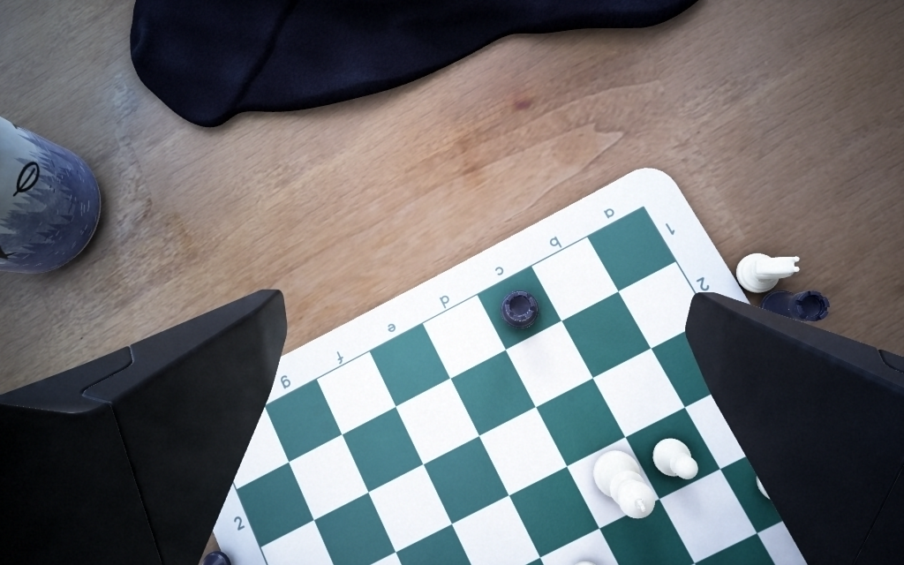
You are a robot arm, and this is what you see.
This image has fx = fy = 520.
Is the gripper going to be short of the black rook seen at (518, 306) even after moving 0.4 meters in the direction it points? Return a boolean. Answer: false
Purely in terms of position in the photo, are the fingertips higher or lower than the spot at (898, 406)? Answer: higher
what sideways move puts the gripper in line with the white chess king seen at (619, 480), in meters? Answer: right 0.080 meters
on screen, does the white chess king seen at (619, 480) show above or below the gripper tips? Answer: below
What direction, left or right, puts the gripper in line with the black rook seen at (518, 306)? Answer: right
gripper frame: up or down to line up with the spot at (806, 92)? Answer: up
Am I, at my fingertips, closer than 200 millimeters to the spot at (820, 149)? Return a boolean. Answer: false
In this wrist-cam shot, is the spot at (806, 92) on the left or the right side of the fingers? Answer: right
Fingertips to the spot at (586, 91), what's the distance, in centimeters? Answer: about 27.0 centimeters
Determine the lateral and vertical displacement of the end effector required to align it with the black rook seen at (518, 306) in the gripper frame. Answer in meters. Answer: right 0.032 meters, down 0.082 meters
